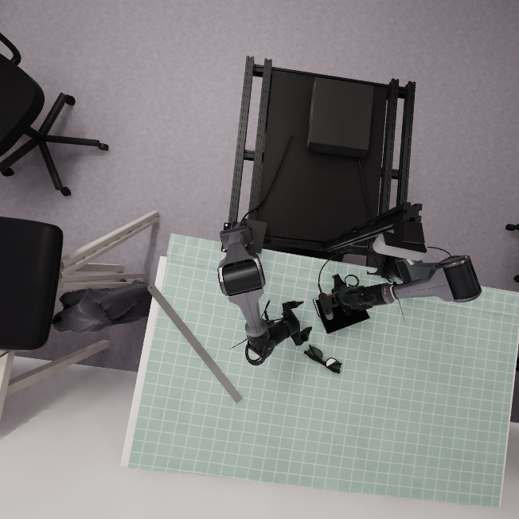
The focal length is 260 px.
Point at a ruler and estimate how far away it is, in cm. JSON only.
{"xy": [173, 318], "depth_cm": 94.6}
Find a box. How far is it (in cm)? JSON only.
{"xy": [342, 103], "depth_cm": 100.0}
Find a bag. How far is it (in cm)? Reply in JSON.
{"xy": [95, 308], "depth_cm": 103.3}
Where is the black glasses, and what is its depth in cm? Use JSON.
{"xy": [329, 363], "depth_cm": 96.1}
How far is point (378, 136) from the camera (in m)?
1.079
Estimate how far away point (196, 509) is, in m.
0.799
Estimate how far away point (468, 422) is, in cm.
101.4
